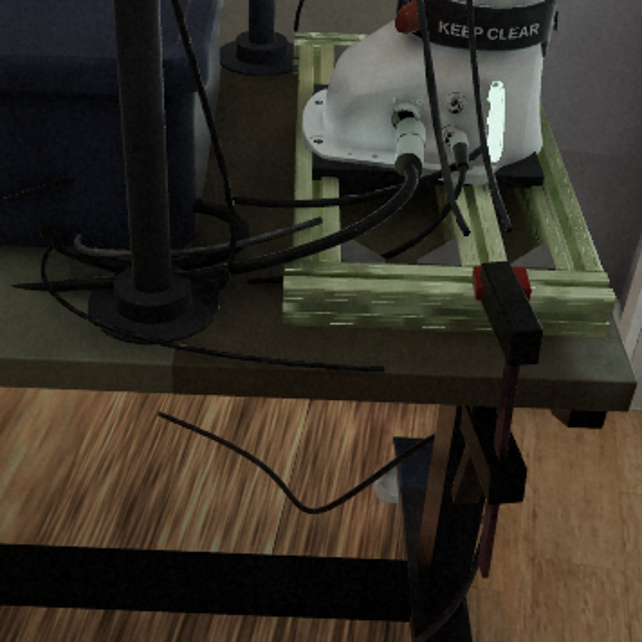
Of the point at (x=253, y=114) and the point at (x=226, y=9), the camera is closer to the point at (x=253, y=114).
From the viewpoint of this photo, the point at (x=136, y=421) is 179 centimeters away.
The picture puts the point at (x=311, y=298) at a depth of 80 centimeters.
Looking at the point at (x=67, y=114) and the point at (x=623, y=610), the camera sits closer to the point at (x=67, y=114).
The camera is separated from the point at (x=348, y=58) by 96 centimeters.
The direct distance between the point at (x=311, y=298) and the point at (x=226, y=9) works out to 111 centimeters.
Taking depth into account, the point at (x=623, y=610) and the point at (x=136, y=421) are 84 centimeters apart.
